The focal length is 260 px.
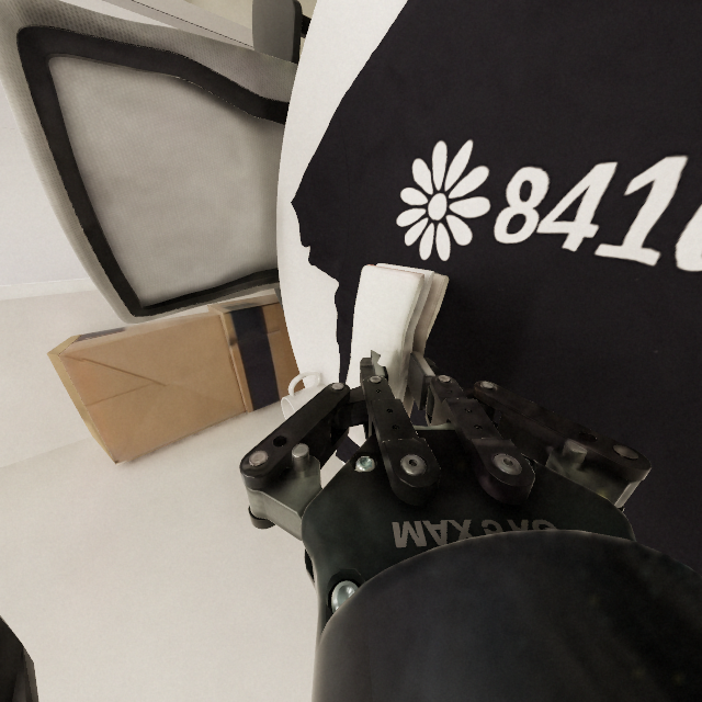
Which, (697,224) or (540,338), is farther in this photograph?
(540,338)

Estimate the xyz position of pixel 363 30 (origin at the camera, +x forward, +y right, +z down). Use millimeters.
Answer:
(287, 14, -356)

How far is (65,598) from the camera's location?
2.243ft

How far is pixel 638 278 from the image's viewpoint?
177mm

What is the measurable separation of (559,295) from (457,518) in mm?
225

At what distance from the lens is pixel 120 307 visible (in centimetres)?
46.8

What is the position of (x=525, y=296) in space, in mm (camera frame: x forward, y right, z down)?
(233, 157, -49)

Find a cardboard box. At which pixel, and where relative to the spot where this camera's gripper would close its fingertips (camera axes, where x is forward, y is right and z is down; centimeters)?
(192, 386), offset (103.5, -76.6, 15.8)

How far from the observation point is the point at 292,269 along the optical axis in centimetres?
57.4

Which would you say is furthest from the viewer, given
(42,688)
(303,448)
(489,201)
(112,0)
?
(112,0)

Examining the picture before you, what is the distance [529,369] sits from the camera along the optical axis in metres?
0.247

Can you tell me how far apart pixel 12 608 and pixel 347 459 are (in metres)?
0.962

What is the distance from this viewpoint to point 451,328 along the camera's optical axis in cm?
30.0

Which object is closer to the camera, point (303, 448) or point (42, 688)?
point (303, 448)

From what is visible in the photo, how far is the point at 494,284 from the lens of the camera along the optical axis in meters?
0.251

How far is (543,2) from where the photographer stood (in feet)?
0.572

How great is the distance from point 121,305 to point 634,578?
633 millimetres

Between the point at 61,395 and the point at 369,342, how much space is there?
1727mm
